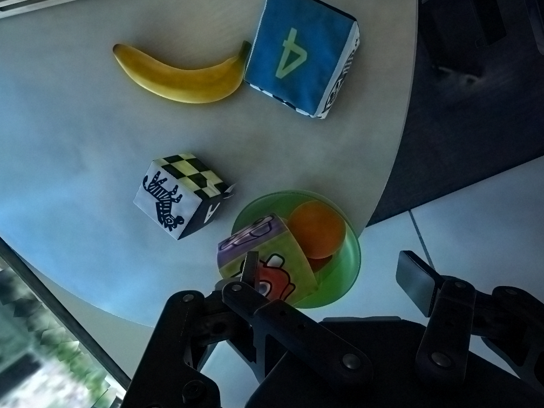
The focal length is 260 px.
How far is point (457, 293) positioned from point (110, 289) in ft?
2.141

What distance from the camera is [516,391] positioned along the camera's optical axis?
63mm

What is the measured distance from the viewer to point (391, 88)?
0.281m

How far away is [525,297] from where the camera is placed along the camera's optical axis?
99mm

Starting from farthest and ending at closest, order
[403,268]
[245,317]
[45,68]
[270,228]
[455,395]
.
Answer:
1. [45,68]
2. [270,228]
3. [403,268]
4. [245,317]
5. [455,395]

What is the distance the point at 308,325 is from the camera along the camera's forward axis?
82mm

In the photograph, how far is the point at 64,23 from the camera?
0.389 m

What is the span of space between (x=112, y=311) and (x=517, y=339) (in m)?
0.708

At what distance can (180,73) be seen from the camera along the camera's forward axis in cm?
32.2

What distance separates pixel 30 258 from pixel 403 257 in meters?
0.795

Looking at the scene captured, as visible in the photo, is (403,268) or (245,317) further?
(403,268)

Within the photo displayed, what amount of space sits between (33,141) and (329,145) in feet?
1.679

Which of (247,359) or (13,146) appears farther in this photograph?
(13,146)

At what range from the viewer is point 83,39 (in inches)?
15.24

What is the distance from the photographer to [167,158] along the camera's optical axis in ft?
1.111

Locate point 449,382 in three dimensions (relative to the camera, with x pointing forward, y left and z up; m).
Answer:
(0.062, -0.046, -0.046)

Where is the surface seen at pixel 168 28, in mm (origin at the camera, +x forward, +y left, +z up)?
(343, 125, 214)
